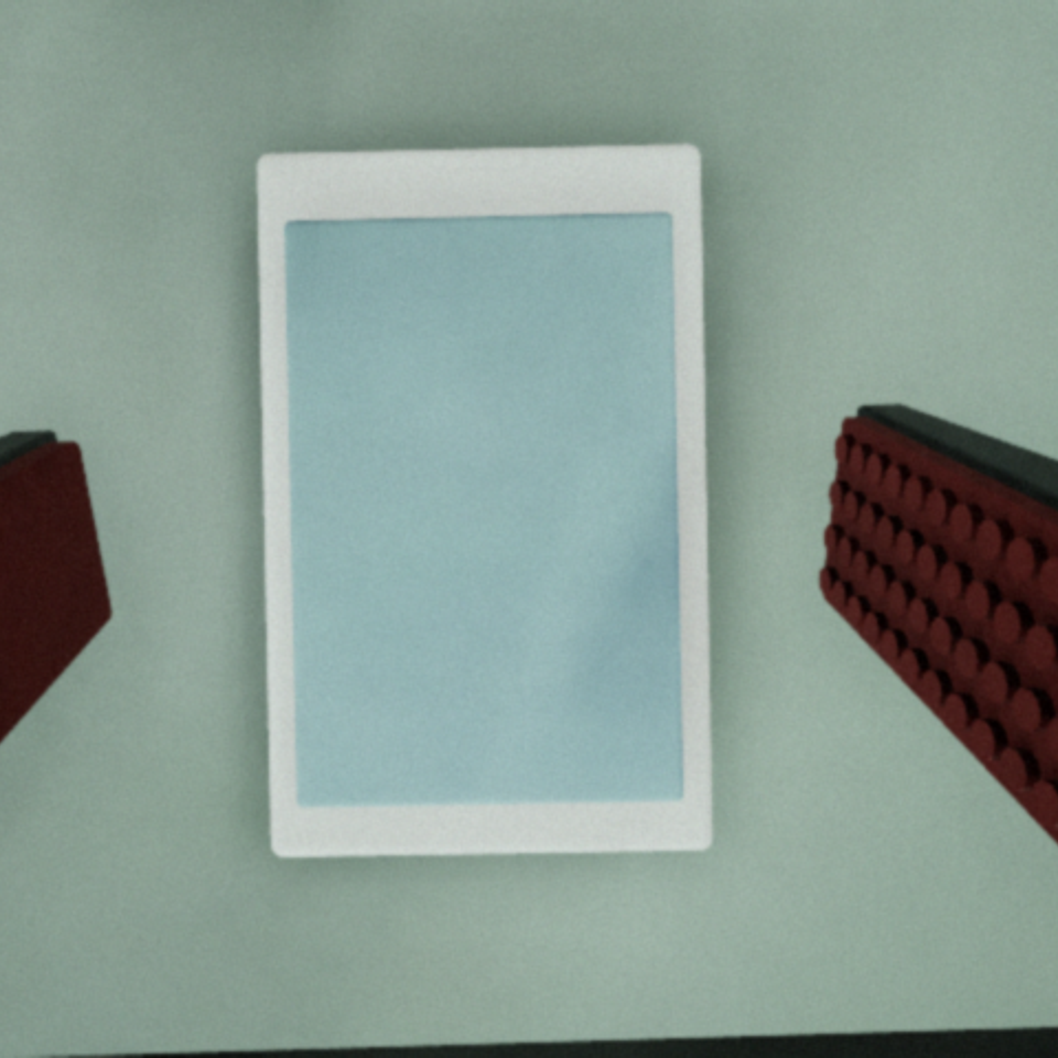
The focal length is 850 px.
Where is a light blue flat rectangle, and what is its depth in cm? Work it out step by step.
Position in the image: (430, 441)
Opposite edges: (478, 216), (489, 804)
Apparent span = sqrt((489 - 478)^2 + (804 - 216)^2) = 588 px
Actual span: about 8.4 cm
Distance = focal length * actual span / apparent span = 850 * 8.4 / 588 = 12.1 cm
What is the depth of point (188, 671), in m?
0.150
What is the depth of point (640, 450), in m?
0.121
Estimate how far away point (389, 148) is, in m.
0.149
